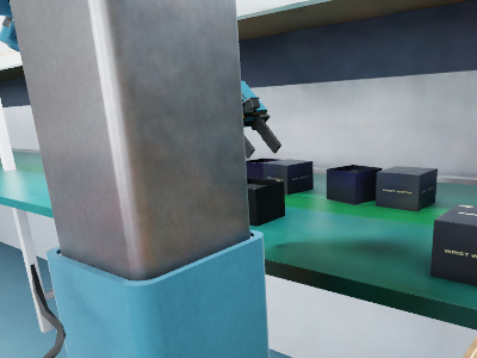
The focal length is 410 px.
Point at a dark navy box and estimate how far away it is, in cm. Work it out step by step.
Location: (415, 187)
Endpoints: (375, 186), (436, 190)
Size in the image = sqrt((436 - 375)^2 + (190 - 186)^2) = 61 px
Actual size: about 12.7 cm
Distance from the camera = focal length * actual size / size in the image = 410 * 12.7 / 61 = 85.4 cm
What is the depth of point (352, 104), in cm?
121.1
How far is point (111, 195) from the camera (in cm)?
27.5
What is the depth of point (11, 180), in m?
1.421
